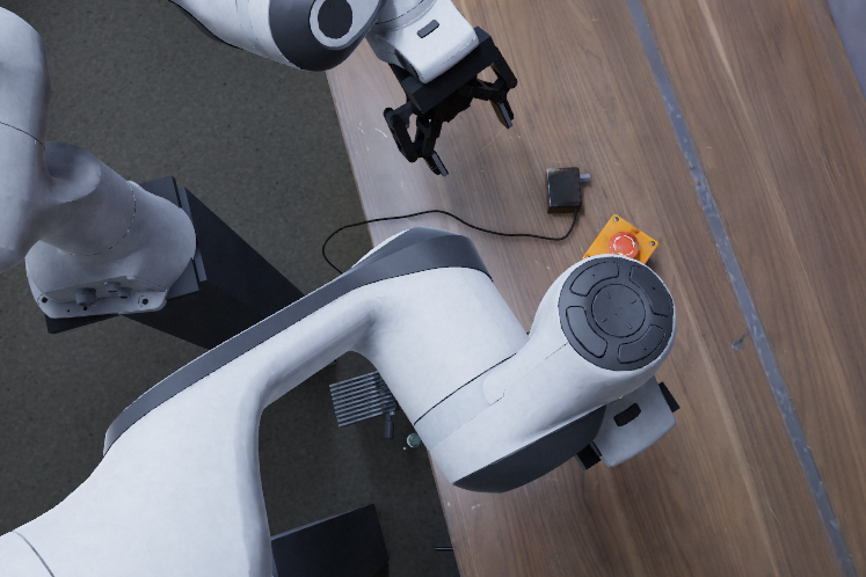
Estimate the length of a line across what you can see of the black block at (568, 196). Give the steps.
True size ≈ 6.2 cm
Opposite edges: (568, 167), (568, 213)
Apparent size = 213 - 167 = 46 px
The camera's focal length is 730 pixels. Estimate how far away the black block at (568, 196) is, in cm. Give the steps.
Depth = focal length × true size / apparent size = 730 × 6.2 / 46 = 98.4 cm
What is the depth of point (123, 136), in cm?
194.6
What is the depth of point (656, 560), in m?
0.941
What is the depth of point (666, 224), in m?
1.021
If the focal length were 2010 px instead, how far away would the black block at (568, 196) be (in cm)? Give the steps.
Depth = focal length × true size / apparent size = 2010 × 6.2 / 46 = 270.9 cm
